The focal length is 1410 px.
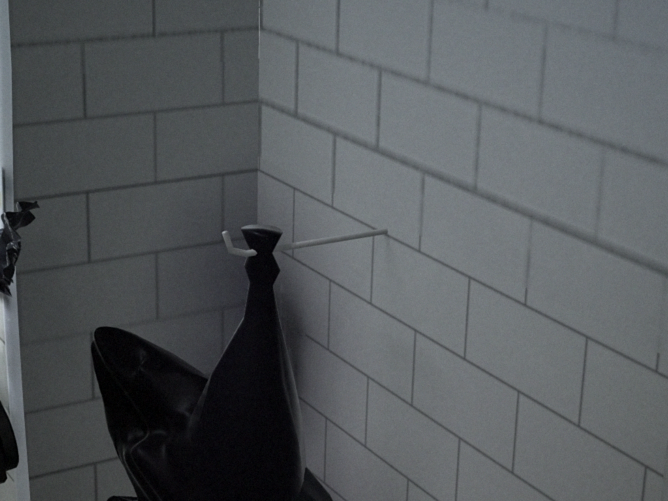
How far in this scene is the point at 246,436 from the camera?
1.655 meters

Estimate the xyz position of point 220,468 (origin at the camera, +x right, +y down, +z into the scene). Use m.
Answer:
(-0.134, 0.258, 1.664)

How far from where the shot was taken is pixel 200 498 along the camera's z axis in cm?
167.8

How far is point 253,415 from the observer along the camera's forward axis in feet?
5.432

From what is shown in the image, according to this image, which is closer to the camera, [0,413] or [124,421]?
[0,413]

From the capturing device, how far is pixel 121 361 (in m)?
1.748

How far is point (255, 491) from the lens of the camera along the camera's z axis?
5.485 ft

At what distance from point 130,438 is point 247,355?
20.8cm

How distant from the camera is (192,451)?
5.536ft

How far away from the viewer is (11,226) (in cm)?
170.0

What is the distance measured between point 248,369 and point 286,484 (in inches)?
5.89

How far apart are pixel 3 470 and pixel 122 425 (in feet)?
0.579

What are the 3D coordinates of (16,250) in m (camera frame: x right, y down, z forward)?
(-0.380, 0.000, 1.687)

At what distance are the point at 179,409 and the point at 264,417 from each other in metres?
0.119

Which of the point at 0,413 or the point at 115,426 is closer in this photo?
the point at 0,413

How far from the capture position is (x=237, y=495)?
1668mm
